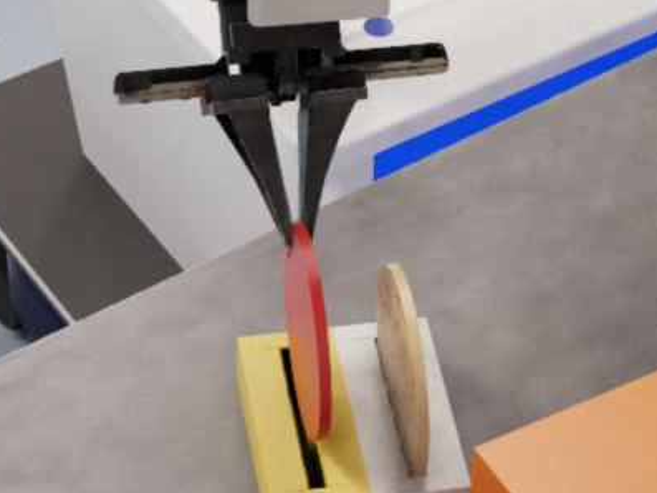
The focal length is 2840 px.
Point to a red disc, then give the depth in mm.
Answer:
(306, 303), 1410 mm

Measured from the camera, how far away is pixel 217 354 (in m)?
1.569

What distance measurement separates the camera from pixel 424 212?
1.655 metres

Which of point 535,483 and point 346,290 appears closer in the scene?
point 535,483

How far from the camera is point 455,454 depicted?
4.832 feet

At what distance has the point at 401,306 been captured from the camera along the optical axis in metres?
1.437

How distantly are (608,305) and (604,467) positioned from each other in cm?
24.3

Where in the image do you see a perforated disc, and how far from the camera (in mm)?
[396, 320], 1457 mm

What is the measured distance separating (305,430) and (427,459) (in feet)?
0.329

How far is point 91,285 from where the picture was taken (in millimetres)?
2446

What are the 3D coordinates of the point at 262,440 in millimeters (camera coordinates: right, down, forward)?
(-34, 101, 1477)

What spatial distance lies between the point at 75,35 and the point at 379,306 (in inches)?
37.25

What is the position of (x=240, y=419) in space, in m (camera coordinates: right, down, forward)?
(-0.047, 0.093, 1.535)

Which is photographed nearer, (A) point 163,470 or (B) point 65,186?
(A) point 163,470

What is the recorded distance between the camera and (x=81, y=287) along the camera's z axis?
244.4 cm

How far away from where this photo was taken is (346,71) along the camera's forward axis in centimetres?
143.9

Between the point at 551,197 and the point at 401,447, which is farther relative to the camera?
the point at 551,197

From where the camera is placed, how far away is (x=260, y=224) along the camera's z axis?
220.8cm

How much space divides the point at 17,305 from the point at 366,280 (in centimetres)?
96.7
